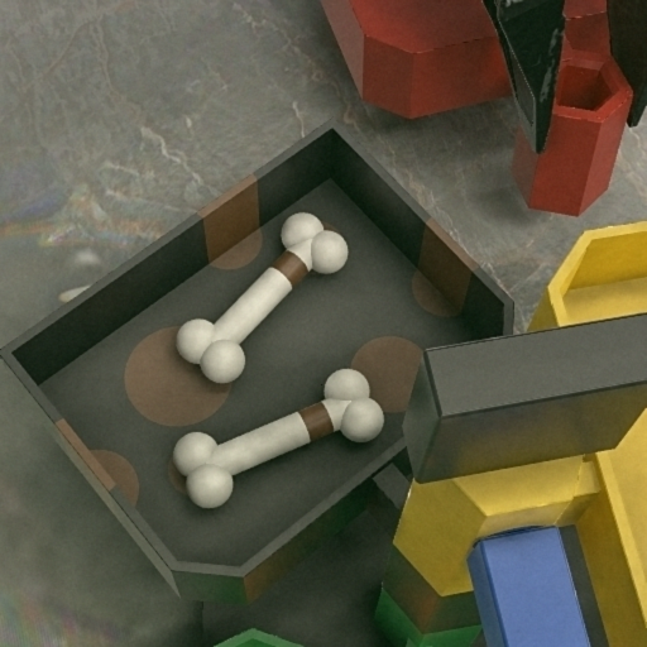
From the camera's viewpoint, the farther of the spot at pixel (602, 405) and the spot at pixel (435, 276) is the spot at pixel (435, 276).
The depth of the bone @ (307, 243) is 42.5 cm.
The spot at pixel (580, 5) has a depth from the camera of 47.8 cm.
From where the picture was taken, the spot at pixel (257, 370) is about 42.0 cm away.
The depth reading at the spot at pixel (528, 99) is 45.1 cm.
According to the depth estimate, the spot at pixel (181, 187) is 52.2 cm from the camera.
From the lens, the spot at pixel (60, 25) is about 55.1 cm away.
